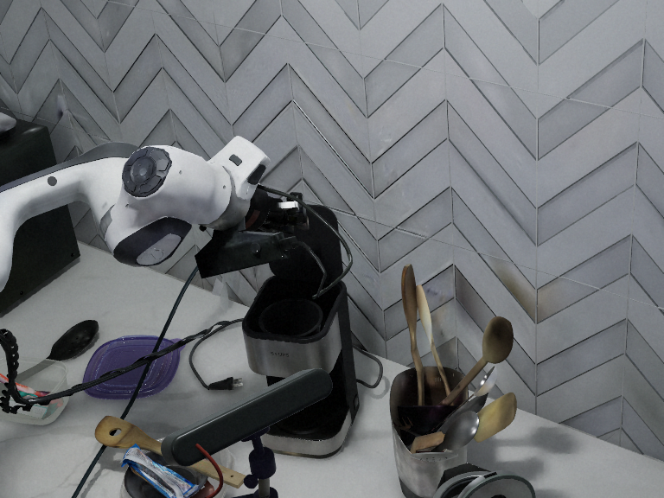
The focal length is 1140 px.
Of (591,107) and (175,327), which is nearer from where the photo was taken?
(591,107)

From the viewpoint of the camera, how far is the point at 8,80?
2.357 meters

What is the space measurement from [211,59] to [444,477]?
2.789ft

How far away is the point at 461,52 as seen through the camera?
1.630m

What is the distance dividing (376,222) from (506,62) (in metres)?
0.418

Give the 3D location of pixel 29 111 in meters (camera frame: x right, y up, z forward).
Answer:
(-0.624, 0.285, 2.362)

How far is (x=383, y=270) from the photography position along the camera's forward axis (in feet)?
6.413

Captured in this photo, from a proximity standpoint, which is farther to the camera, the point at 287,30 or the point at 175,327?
the point at 175,327

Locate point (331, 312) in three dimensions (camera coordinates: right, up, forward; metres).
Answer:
(-0.001, -0.099, 1.777)

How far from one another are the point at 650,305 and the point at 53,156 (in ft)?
4.012

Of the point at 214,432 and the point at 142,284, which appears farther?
the point at 142,284

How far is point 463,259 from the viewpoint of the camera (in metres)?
1.829

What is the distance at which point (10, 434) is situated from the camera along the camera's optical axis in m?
1.991

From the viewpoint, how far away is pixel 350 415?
1.911 m

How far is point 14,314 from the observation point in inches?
90.37

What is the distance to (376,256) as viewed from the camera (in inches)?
76.82

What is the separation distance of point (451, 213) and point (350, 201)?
0.201 metres
